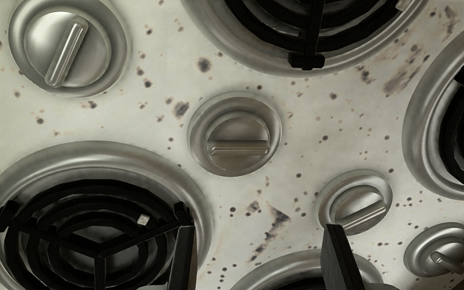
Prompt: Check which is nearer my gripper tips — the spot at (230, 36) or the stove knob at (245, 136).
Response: stove knob at (245, 136)

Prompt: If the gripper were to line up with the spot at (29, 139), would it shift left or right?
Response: left

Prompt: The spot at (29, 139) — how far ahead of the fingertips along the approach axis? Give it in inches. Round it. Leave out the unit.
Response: 2

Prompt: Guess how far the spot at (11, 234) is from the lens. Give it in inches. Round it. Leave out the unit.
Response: 9

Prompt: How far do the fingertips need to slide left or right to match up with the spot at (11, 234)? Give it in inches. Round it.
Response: 5 to the left

